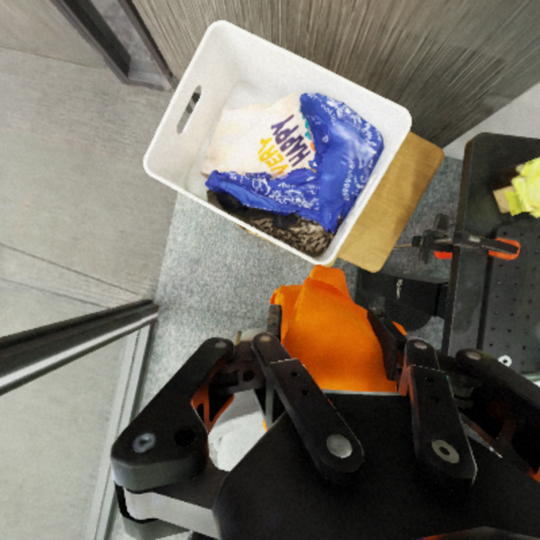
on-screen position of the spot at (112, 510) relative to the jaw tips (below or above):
below
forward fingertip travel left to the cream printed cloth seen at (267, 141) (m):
0.41
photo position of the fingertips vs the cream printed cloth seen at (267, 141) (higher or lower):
lower
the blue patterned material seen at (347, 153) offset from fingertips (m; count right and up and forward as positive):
[+0.10, +0.13, +0.39]
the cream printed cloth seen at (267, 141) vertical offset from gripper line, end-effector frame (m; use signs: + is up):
+0.16
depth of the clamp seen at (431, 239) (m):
0.50
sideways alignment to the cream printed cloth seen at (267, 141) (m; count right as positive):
-0.05
